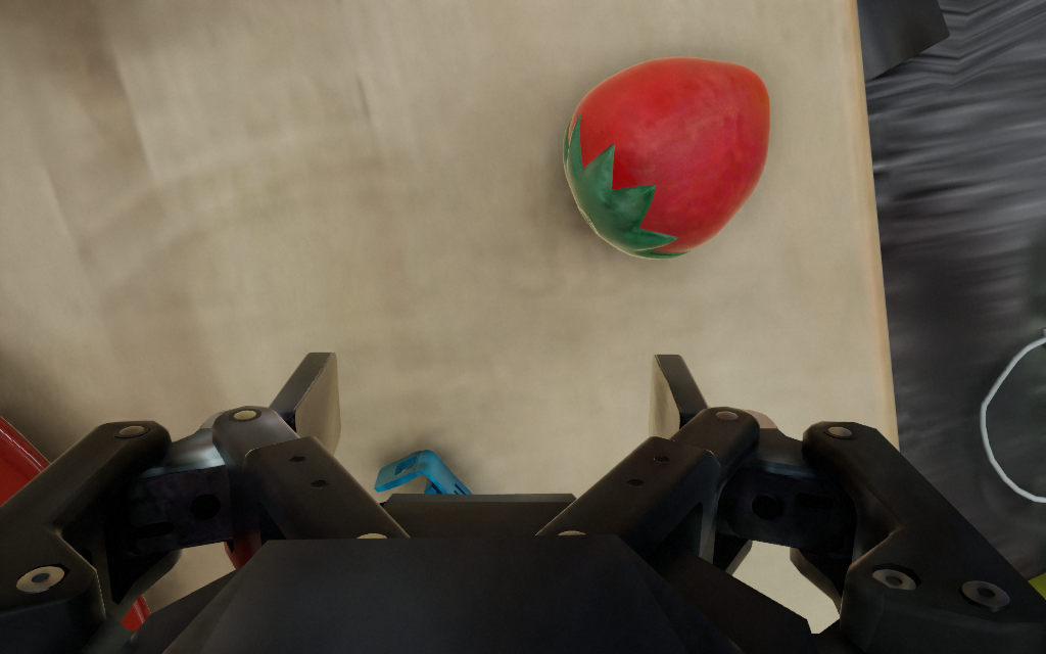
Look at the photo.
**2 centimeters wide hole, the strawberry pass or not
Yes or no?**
no

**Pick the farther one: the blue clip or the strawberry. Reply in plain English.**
Farther: the blue clip

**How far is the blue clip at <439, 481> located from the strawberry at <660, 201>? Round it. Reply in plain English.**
They're about 10 centimeters apart.

